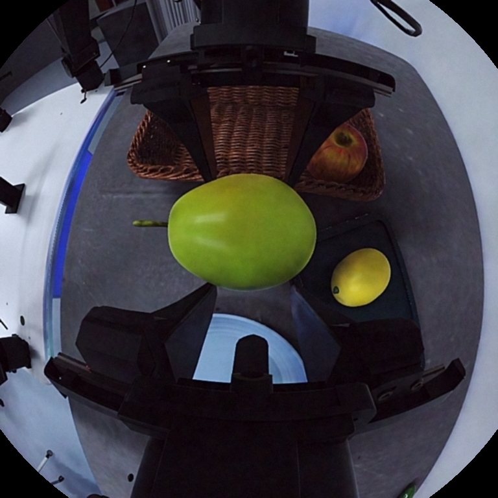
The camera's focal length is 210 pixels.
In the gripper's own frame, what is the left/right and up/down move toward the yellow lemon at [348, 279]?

You'd move 0.09 m to the right and 0.02 m down.

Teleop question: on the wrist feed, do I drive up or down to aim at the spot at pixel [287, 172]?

Up, toward the spot at pixel [287, 172].

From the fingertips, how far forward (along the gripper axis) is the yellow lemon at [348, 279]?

The yellow lemon at [348, 279]: 0.05 m.

